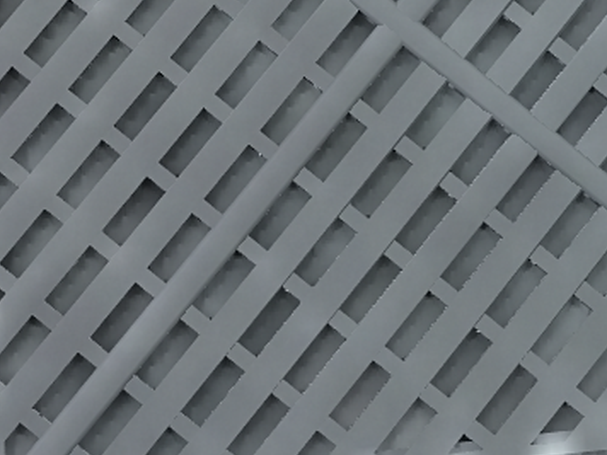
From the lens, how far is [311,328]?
41.0 cm

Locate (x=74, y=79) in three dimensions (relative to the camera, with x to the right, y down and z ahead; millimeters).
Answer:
(-52, -33, 410)

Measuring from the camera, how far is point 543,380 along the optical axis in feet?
1.352

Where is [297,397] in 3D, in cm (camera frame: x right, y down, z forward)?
(-0.1, 3.8, 40.9)

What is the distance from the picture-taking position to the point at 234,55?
41.3 centimetres

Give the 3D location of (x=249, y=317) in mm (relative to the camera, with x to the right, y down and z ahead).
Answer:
(-12, 20, 409)

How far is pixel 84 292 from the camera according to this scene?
407 millimetres

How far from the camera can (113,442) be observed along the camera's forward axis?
15.93 inches

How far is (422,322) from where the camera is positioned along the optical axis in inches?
16.30

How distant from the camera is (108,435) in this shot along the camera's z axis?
408 millimetres

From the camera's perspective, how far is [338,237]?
1.360ft

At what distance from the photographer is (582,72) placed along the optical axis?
418mm
